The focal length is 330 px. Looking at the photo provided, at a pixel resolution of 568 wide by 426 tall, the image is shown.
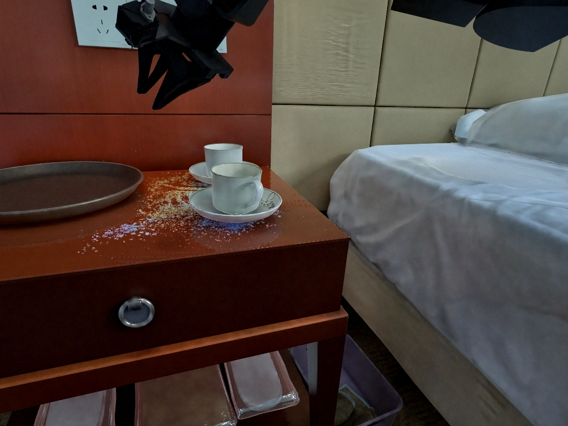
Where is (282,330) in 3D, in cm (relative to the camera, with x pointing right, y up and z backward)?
(-0.2, -15.8, -44.9)

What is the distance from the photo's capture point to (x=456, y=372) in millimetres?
566

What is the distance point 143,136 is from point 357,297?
2.084 feet

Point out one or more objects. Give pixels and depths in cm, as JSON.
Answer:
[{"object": "white pillow", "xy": [534, 117], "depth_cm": 88.7}, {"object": "nightstand", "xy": [107, 302], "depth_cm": 36.5}, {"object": "dark brown tray", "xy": [75, 198], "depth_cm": 52.3}, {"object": "white cup", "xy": [242, 181], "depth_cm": 44.6}]

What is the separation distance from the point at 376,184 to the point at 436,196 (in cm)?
17.2

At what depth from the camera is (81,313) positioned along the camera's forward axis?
0.360 meters

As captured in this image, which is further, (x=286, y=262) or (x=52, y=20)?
(x=52, y=20)

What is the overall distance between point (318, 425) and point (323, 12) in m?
0.843

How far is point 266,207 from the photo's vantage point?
19.72 inches

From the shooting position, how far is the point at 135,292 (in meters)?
0.371

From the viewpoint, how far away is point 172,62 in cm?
36.1

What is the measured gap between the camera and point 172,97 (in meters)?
0.420

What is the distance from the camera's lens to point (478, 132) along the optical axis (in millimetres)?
965

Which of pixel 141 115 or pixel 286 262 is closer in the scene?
pixel 286 262

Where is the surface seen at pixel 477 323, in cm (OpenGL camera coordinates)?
(29.6, -16.9, -50.9)

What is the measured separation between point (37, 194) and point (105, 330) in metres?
0.294

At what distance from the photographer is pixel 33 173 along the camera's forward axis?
61.7cm

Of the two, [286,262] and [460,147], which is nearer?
[286,262]
